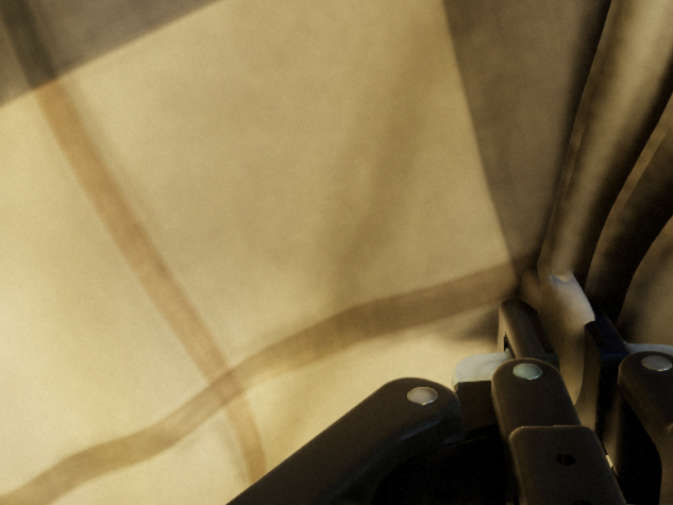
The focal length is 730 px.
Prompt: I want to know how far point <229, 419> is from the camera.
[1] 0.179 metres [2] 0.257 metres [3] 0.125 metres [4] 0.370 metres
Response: [1] 0.179 metres

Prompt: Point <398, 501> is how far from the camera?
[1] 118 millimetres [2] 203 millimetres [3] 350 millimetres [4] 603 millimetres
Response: [1] 118 millimetres

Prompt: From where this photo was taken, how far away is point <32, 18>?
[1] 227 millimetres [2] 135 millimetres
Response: [2] 135 millimetres

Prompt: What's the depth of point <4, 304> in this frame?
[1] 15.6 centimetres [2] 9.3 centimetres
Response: [1] 15.6 centimetres

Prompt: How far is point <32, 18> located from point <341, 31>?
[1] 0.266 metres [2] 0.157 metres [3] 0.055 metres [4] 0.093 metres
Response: [3] 0.055 metres

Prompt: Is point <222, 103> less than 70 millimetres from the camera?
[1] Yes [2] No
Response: [2] No

